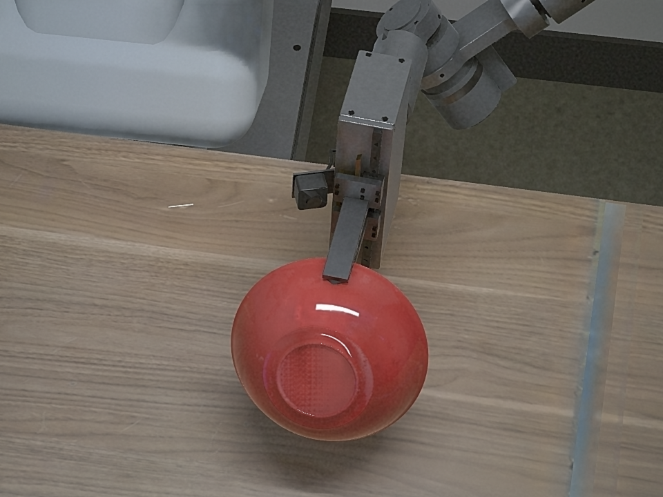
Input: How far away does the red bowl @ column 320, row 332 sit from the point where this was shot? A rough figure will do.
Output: The z-distance from the camera to the red bowl @ column 320, row 332 is 1.6 m.
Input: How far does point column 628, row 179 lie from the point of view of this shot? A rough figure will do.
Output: The photo places point column 628, row 179 at a depth of 2.9 m.
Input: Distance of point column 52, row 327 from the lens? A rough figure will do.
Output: In this image, the depth of point column 52, row 327 is roughly 1.8 m.
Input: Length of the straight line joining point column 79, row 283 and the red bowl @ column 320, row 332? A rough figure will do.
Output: Taking depth into account, point column 79, row 283 and the red bowl @ column 320, row 332 are 0.3 m apart.
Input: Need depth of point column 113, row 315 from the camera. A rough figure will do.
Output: Along the camera's viewing axis, point column 113, row 315 is 1.8 m out.
